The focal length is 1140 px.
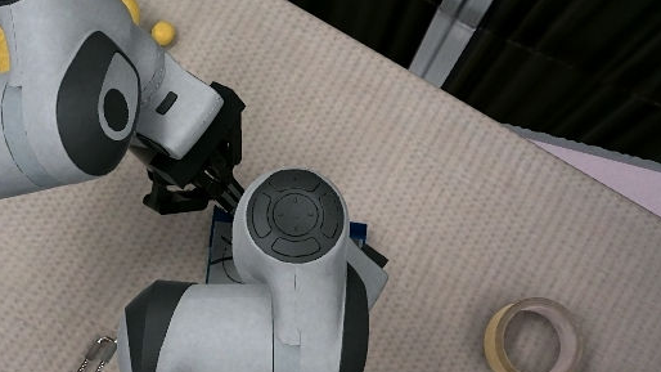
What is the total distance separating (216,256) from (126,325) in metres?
0.375

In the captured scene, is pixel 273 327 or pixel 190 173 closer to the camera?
pixel 273 327

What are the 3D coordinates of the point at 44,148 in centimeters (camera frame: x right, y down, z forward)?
(-20.7, -2.7, 81.8)

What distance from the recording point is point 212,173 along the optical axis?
3.555ft

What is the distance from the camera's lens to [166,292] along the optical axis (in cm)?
82.1

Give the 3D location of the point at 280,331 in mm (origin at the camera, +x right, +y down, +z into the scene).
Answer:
(-35, 103, 804)

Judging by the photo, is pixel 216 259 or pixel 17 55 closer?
pixel 17 55

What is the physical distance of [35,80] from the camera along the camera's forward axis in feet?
2.688

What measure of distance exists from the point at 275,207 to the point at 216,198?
297mm

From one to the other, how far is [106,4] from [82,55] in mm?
60

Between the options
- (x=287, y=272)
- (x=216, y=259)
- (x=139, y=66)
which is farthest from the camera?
(x=216, y=259)

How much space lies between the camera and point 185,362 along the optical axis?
79.4 centimetres

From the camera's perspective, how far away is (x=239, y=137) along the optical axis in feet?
3.508

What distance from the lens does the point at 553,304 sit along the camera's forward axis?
1.157 m

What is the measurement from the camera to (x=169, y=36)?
121.4 centimetres

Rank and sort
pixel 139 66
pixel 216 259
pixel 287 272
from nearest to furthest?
1. pixel 287 272
2. pixel 139 66
3. pixel 216 259

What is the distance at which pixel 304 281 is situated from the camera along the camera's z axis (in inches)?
31.22

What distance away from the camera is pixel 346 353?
815 millimetres

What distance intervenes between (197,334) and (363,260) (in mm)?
188

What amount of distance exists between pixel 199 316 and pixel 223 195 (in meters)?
0.286

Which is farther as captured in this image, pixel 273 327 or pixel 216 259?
pixel 216 259

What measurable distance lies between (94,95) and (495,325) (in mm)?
520

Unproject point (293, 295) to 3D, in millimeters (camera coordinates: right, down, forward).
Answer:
(-26, 76, 796)
